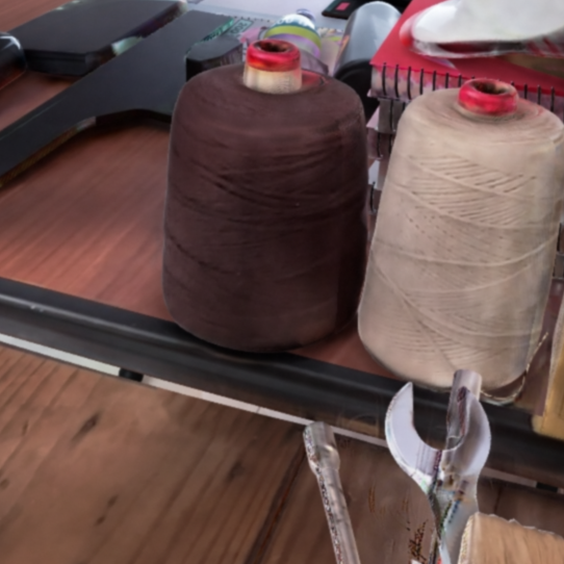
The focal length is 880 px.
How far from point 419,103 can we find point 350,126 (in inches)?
1.64

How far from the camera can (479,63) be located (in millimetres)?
605

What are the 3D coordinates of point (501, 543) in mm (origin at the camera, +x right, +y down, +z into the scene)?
(85, 101, 342)

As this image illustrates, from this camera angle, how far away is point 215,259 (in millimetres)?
524

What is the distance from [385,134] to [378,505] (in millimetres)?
256

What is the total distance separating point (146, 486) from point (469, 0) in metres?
0.393

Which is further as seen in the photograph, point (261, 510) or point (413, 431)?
point (261, 510)

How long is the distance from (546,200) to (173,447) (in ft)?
0.946

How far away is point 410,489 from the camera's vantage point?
0.564 meters

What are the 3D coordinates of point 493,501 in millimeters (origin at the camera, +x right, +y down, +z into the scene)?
(134, 139, 560)

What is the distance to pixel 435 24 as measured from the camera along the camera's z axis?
631mm

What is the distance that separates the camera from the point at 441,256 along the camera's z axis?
1.582 ft

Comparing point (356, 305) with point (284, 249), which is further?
point (356, 305)

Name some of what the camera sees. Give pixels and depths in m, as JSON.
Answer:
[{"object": "open-ended spanner", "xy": [449, 478], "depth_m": 0.365}, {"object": "brown yarn cone", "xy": [251, 138], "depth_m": 0.484}, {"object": "beige yarn cone", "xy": [467, 175], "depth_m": 0.456}]

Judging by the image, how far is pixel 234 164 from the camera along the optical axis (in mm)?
492

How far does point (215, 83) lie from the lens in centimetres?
52.1

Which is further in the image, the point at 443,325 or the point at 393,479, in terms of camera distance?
the point at 393,479

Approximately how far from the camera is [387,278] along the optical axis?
51.4cm
